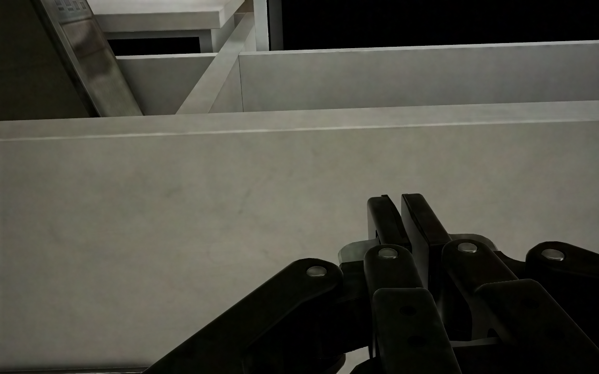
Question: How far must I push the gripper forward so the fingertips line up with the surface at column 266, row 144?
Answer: 3.7 inches

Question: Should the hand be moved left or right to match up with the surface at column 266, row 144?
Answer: left

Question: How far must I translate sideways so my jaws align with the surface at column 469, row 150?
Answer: right: 2.2 inches

